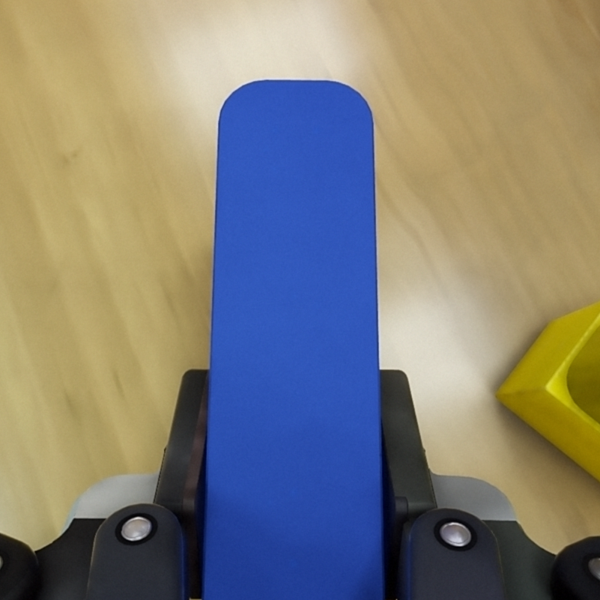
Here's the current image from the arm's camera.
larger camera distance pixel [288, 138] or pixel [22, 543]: pixel [288, 138]
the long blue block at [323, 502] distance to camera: 9.8 cm
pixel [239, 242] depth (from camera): 10.7 cm
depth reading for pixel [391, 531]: 9.7 cm
